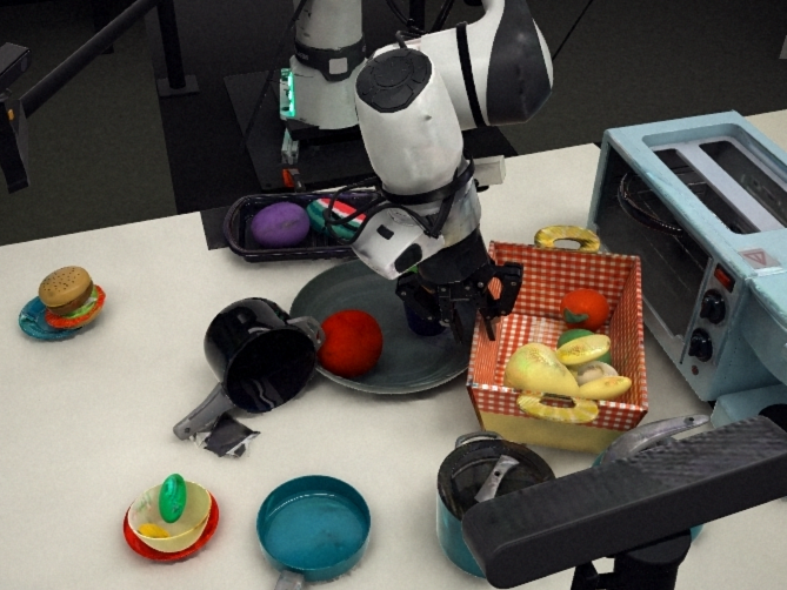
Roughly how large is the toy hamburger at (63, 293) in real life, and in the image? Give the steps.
Actual span ≈ 7.9 cm
Edges: (48, 275), (88, 323)
Apparent span = √((88 - 48)² + (323 - 275)²) = 62 px
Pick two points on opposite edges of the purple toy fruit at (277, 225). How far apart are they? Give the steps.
Actual span ≈ 8.2 cm
Edges: (250, 225), (309, 225)
Apparent span = 309 - 250 = 59 px
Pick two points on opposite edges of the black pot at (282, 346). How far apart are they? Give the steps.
Actual span ≈ 11.1 cm
Edges: (208, 364), (297, 394)
Apparent span = √((297 - 208)² + (394 - 364)²) = 94 px
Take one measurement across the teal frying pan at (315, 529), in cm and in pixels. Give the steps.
Actual span ≈ 9.4 cm
Edges: (265, 558), (363, 554)
Apparent span = √((363 - 265)² + (558 - 554)²) = 98 px
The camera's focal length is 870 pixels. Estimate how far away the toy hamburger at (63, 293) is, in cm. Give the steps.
Distance = focal length × actual span / apparent span = 870 × 7.9 / 62 = 110.9 cm
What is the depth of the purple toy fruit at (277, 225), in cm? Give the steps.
Distance = focal length × actual span / apparent span = 870 × 8.2 / 59 = 120.9 cm
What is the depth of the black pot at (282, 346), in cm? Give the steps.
Distance = focal length × actual span / apparent span = 870 × 11.1 / 94 = 102.7 cm
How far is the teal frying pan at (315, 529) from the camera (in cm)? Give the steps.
Distance = focal length × actual span / apparent span = 870 × 9.4 / 98 = 83.4 cm
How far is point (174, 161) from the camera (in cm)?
156.1
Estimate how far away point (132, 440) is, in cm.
98.8
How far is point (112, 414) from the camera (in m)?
1.020
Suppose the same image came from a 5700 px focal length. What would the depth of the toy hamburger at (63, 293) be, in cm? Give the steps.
Distance = focal length × actual span / apparent span = 5700 × 7.9 / 62 = 726.3 cm
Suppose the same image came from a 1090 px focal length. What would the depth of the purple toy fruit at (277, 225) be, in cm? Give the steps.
Distance = focal length × actual span / apparent span = 1090 × 8.2 / 59 = 151.5 cm
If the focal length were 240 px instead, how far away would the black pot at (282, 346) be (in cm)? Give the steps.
Distance = focal length × actual span / apparent span = 240 × 11.1 / 94 = 28.3 cm
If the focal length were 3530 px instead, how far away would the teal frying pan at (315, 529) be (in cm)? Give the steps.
Distance = focal length × actual span / apparent span = 3530 × 9.4 / 98 = 338.6 cm
